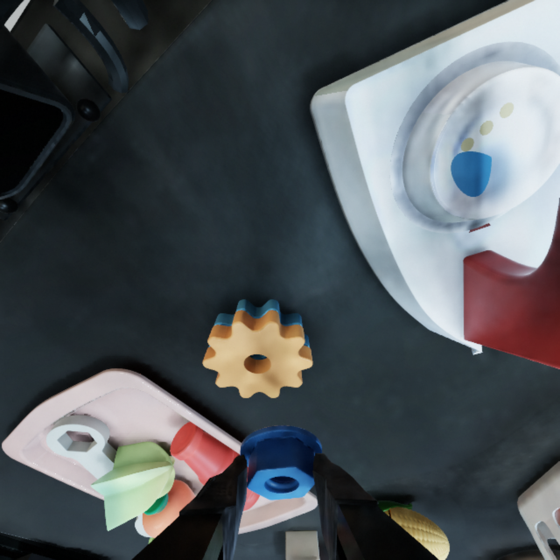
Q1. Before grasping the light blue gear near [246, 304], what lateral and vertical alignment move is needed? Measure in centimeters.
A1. left by 1.7 centimeters, up by 5.5 centimeters

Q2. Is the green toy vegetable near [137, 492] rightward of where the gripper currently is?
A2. no

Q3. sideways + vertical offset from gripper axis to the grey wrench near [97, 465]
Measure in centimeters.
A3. left by 13.3 centimeters, down by 7.4 centimeters

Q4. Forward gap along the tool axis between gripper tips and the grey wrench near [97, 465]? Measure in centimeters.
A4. 6.8 centimeters

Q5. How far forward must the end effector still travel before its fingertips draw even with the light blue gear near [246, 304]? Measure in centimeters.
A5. 3.2 centimeters

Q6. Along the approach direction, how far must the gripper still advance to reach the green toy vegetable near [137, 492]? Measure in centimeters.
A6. 5.3 centimeters

